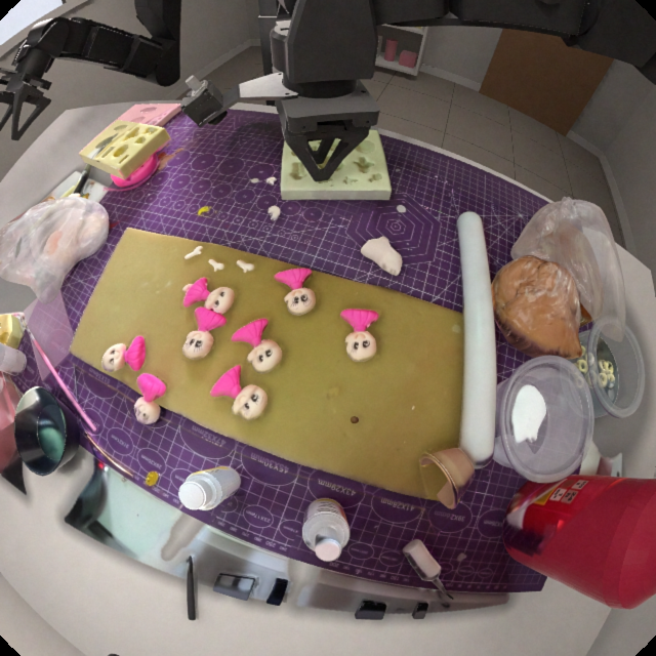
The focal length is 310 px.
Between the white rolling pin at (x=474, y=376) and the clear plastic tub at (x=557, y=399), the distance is seven centimetres.
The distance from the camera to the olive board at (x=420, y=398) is twenty-two centimetres.
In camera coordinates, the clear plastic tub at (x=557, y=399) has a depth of nineteen centimetres.
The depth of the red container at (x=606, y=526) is ten centimetres.
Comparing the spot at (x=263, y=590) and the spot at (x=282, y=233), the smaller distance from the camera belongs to the spot at (x=263, y=590).
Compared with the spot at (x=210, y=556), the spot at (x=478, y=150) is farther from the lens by one hundred twenty-three centimetres.
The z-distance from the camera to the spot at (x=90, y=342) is twenty-three centimetres.
